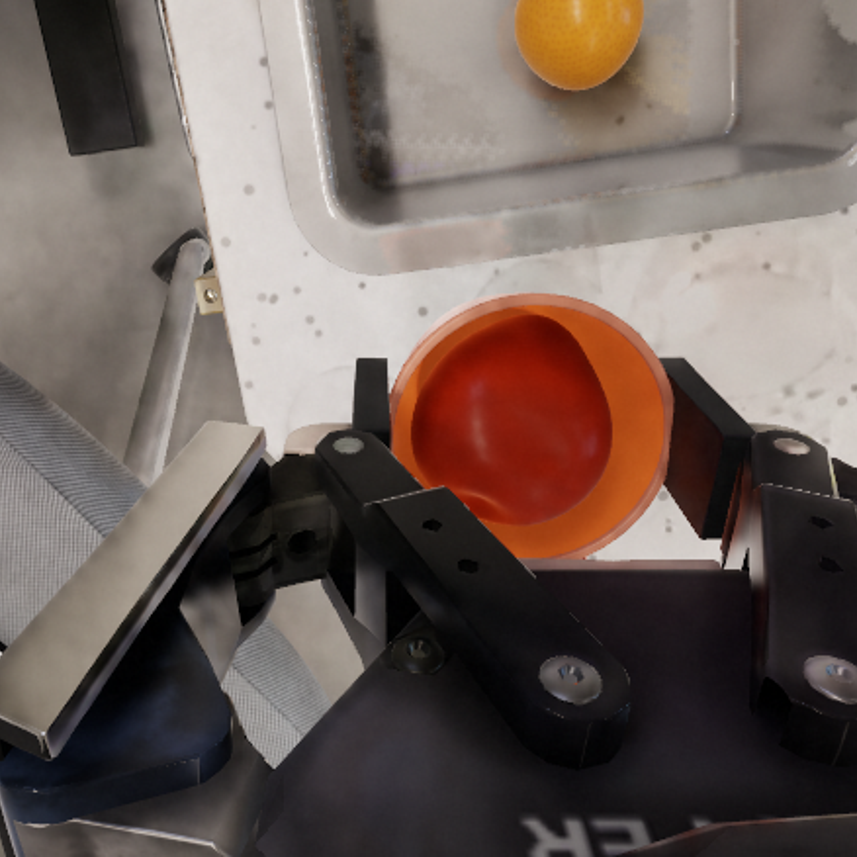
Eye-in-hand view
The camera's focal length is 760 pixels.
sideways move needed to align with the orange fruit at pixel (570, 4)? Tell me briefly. 3 centimeters to the right or so.
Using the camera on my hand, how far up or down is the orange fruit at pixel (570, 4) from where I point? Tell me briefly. Just 8 centimeters up.
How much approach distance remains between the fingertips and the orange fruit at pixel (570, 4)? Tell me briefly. Approximately 12 centimeters.
